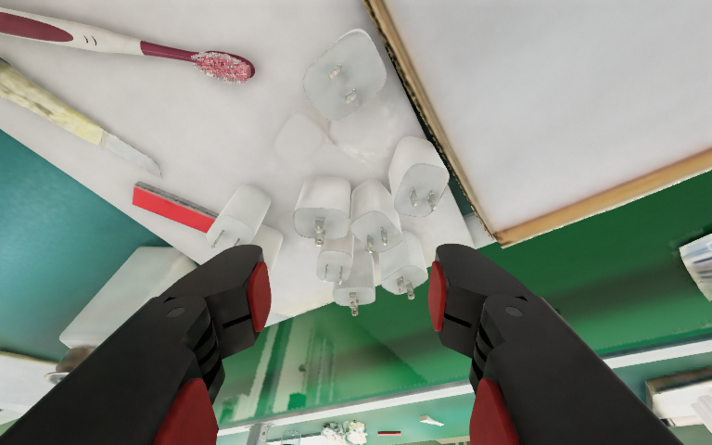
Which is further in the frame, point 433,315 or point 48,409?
point 433,315

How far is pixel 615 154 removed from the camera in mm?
194

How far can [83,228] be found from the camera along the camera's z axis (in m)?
0.272

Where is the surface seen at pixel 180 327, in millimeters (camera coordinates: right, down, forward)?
(-65, 39, 92)

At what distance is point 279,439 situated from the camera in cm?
88.6

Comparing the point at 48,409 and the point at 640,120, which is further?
the point at 640,120

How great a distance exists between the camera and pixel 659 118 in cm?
17.7

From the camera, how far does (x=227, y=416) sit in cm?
76.6

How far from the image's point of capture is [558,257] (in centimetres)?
30.4

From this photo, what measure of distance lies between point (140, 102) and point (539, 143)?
0.292 metres

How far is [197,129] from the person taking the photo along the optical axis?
0.623 ft

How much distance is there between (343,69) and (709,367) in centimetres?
82.9

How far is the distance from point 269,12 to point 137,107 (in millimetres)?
118

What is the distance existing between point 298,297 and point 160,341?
245mm

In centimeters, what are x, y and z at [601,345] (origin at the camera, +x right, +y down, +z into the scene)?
(43.2, 21.6, 44.3)

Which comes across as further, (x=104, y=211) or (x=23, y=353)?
(x=23, y=353)

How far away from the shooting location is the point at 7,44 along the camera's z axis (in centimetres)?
15.8

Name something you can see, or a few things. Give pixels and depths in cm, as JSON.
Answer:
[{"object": "red block", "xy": [155, 197], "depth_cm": 22.1}, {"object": "white power adapter", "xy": [317, 201], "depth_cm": 18.3}, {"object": "utility knife", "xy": [13, 85], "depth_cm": 16.3}]
